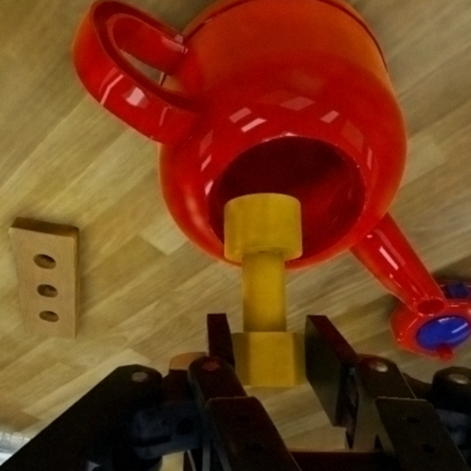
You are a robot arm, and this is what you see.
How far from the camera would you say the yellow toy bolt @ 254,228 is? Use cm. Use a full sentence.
Along the camera's viewing axis, the yellow toy bolt @ 254,228 is 15.9cm out.
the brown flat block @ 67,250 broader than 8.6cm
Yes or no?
No
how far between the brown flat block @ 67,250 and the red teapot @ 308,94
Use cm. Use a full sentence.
The vector from the brown flat block @ 67,250 to the red teapot @ 308,94 has a length of 19.4cm.
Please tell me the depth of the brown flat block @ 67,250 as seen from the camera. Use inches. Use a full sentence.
The brown flat block @ 67,250 is at a depth of 11.8in.
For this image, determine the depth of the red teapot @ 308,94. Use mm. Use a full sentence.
In this image, the depth of the red teapot @ 308,94 is roughly 150mm.
